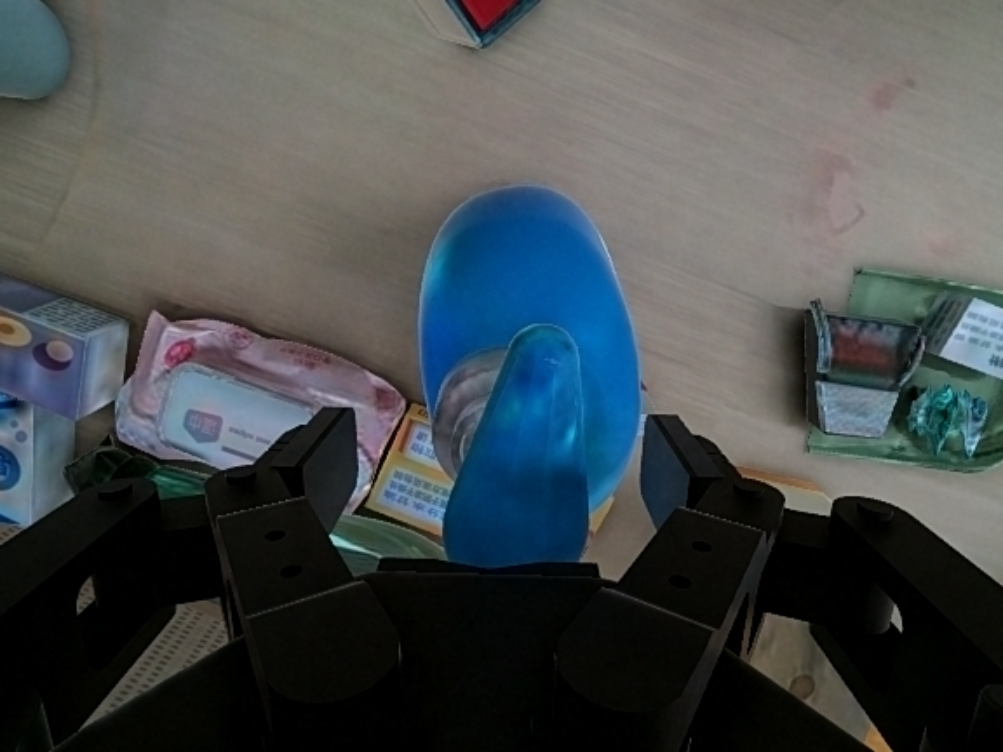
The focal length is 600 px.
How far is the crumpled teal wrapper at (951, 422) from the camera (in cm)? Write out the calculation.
Physical span ≈ 4.6 cm
Edges: (909, 412), (981, 430)
Span in pixels = √((981 - 909)² + (430 - 412)²) = 74 px
Distance = focal length × physical span / span in pixels = 600 × 4.6 / 74 = 37.3 cm
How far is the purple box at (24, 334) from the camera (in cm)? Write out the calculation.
Physical span ≈ 6.9 cm
Edges: (3, 391), (42, 287)
Span in pixels = √((42 - 3)² + (391 - 287)²) = 111 px
Distance = focal length × physical span / span in pixels = 600 × 6.9 / 111 = 37.3 cm
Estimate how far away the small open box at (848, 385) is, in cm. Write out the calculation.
Physical span ≈ 7.3 cm
Edges: (835, 435), (868, 317)
Span in pixels = √((868 - 835)² + (435 - 317)²) = 123 px
Distance = focal length × physical span / span in pixels = 600 × 7.3 / 123 = 35.6 cm
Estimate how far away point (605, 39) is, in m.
0.33
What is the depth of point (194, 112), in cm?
34.9
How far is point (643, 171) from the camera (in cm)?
35.4
